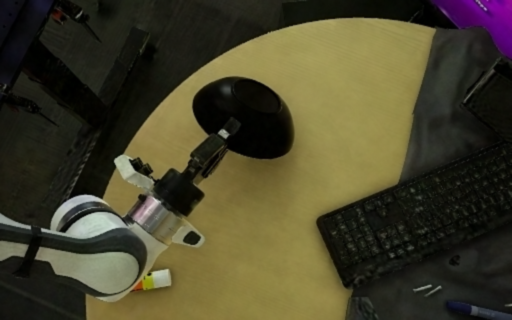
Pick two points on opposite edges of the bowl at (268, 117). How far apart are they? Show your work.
Real size ≈ 19.0 cm
Edges: (204, 86), (290, 149)
Apparent size = √((290 − 204)² + (149 − 86)²) = 107 px
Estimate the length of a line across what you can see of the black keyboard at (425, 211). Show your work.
Real size ≈ 14.4 cm
Edges: (411, 178), (442, 250)
Apparent size = √((442 − 411)² + (250 − 178)²) = 78 px
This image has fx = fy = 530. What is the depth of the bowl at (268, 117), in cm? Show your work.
Depth = focal length × real size / apparent size = 530 × 19.0 / 107 = 94.1 cm
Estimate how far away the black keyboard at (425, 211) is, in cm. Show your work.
Depth = focal length × real size / apparent size = 530 × 14.4 / 78 = 97.8 cm
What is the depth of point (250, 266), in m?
0.995
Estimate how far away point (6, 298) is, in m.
1.680
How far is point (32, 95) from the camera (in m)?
1.803
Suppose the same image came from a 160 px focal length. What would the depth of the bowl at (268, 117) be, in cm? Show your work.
Depth = focal length × real size / apparent size = 160 × 19.0 / 107 = 28.4 cm
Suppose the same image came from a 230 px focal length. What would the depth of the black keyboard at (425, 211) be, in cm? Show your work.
Depth = focal length × real size / apparent size = 230 × 14.4 / 78 = 42.5 cm
